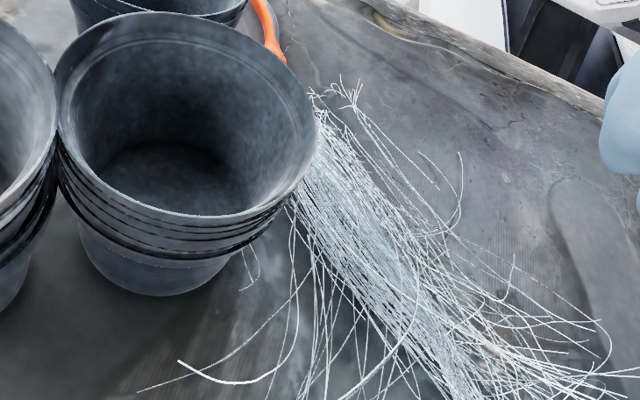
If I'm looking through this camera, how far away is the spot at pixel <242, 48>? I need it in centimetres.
Roughly 35.3 cm.
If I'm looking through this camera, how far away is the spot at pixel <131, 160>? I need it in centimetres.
Roughly 38.4 cm.
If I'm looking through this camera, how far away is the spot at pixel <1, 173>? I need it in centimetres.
Roughly 33.2 cm.
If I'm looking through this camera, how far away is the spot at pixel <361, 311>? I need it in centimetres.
Roughly 43.6 cm.
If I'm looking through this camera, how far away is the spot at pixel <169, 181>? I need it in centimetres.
Roughly 38.6 cm.
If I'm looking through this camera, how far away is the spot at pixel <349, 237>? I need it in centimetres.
Roughly 44.0 cm.
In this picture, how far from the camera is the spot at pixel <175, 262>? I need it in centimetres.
About 31.2 cm.
